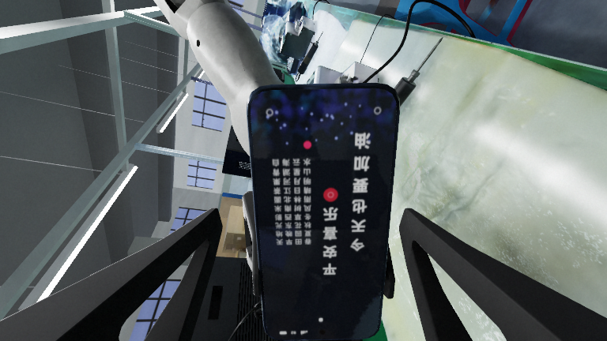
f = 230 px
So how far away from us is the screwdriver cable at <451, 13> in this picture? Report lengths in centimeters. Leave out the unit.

45.9

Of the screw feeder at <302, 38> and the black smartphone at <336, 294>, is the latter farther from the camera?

nope

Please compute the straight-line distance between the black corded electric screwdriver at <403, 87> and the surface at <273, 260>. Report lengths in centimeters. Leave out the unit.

41.9

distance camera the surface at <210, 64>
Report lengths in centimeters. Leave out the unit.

35.6

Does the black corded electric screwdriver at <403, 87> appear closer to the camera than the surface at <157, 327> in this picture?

nope

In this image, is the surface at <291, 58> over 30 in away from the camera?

yep

